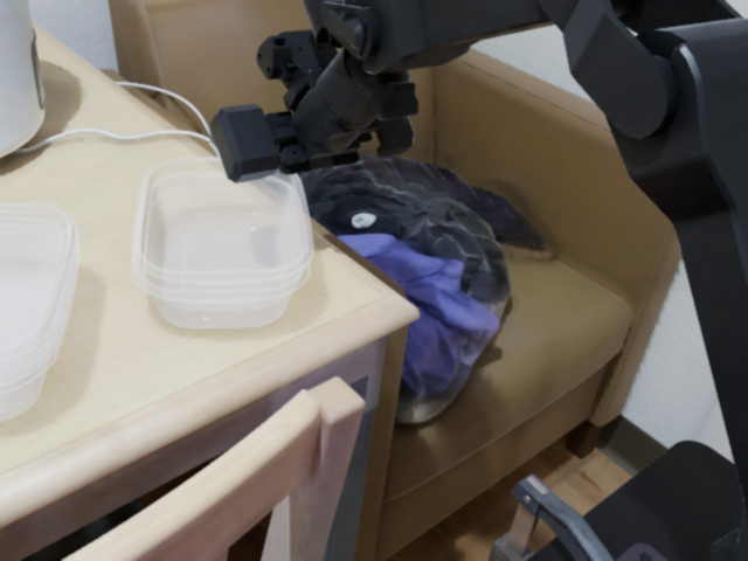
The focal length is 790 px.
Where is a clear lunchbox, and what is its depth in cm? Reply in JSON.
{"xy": [185, 311], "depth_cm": 66.3}
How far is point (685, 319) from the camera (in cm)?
142.6
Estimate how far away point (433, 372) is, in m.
1.09
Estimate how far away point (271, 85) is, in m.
1.33
